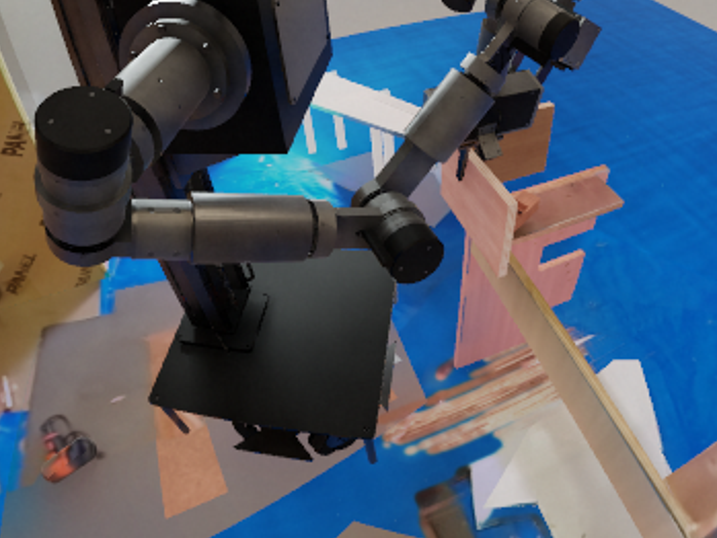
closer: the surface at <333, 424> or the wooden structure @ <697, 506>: the wooden structure @ <697, 506>
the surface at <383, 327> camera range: 43.9 in
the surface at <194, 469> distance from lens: 49.4 in
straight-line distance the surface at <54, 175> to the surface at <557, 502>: 47.6 in
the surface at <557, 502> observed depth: 42.2 in
